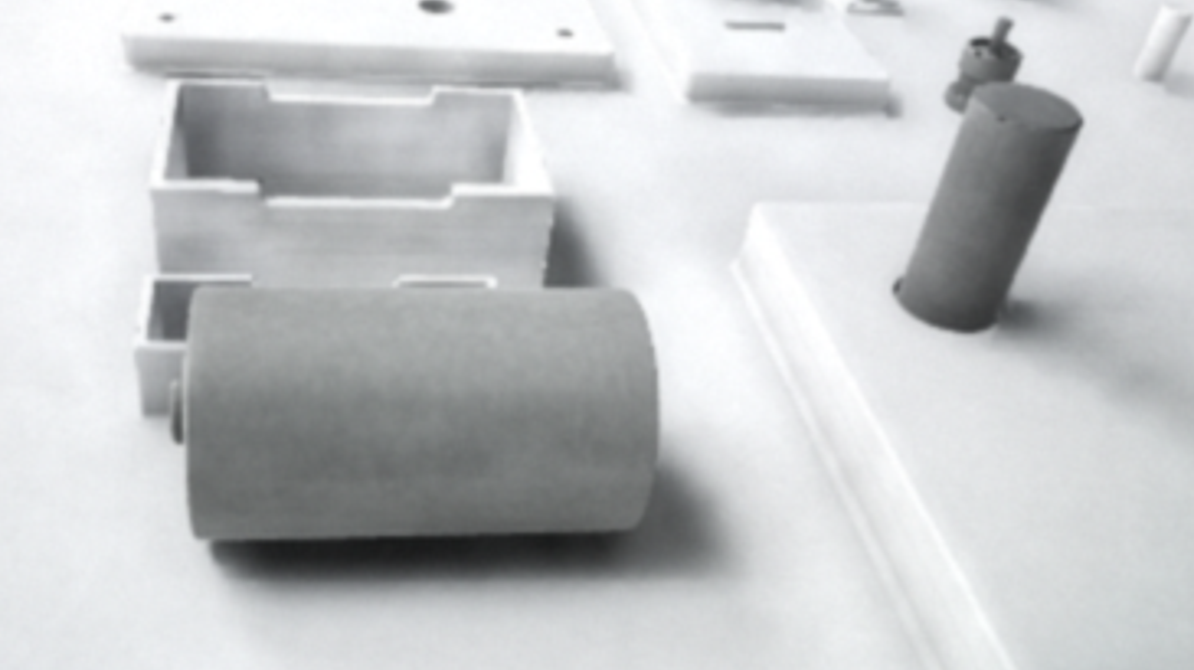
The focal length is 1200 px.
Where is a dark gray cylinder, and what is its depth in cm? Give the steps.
Pixel: (963, 279)
Edges: (931, 326), (1036, 88)
Apparent size = sqrt((1036 - 931)^2 + (326 - 88)^2) = 260 px
True size ≈ 3.9 cm
Depth = focal length * true size / apparent size = 1200 * 3.9 / 260 = 18.0 cm
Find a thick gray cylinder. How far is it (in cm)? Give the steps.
Pixel: (397, 377)
Edges: (170, 411), (660, 411)
Apparent size = 660 - 170 = 490 px
True size ≈ 5.9 cm
Depth = focal length * true size / apparent size = 1200 * 5.9 / 490 = 14.4 cm
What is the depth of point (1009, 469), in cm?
16.6
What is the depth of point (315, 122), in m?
0.227
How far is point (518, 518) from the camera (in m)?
0.153
